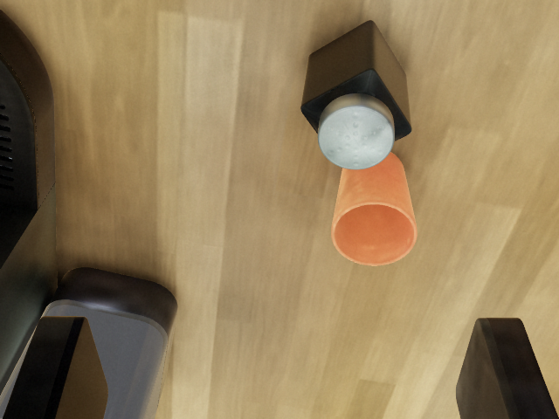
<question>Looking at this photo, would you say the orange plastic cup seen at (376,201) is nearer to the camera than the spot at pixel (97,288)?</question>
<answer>yes</answer>
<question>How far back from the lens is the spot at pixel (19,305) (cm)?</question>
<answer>35.5 cm</answer>
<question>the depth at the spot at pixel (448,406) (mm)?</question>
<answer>467 mm</answer>
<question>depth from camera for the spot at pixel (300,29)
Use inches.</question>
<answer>11.7 in</answer>
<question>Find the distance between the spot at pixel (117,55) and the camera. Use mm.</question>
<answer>315 mm</answer>
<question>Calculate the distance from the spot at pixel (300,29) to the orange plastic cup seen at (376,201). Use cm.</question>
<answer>8.8 cm</answer>
